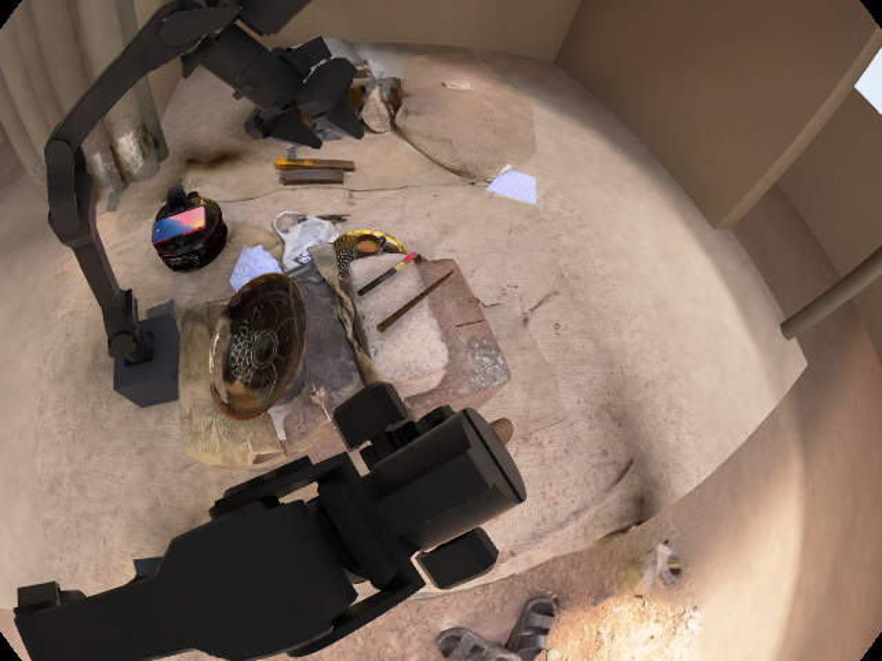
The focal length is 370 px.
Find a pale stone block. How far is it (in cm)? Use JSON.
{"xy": [418, 357], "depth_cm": 46.4}
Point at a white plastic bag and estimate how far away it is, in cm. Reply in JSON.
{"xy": [321, 232], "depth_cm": 92.9}
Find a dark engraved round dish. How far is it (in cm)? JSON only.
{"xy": [251, 397], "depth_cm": 43.4}
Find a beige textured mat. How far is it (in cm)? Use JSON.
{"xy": [478, 145], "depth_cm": 130.1}
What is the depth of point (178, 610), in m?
0.10
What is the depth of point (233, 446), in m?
0.41
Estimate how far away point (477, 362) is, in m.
0.56
